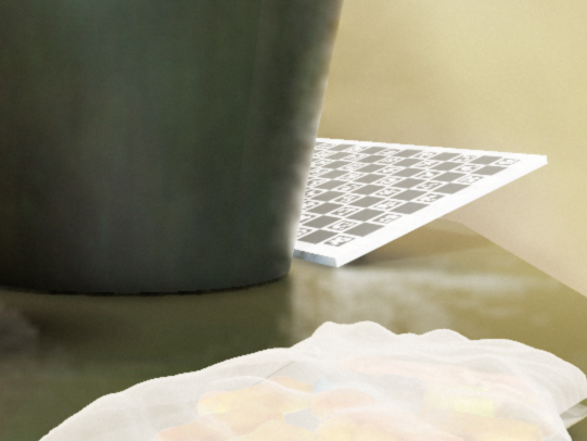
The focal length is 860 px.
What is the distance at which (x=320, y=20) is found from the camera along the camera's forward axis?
1.344 feet

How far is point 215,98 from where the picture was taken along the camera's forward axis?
37.5 centimetres

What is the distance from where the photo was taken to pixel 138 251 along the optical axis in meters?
0.38

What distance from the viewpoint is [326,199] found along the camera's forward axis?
59.6cm

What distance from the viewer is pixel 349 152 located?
2.333ft

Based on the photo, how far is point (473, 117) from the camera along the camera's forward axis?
2.697 ft

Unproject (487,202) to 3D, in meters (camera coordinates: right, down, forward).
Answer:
(0.189, -0.018, 0.830)

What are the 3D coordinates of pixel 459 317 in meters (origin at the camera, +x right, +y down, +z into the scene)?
(0.071, 0.042, 0.364)

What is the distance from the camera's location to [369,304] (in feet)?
1.26

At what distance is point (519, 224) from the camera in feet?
2.73

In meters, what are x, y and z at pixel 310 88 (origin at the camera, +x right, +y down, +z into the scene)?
(0.009, -0.062, 0.418)

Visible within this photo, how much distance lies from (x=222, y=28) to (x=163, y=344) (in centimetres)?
13.8

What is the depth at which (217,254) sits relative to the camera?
1.300 ft
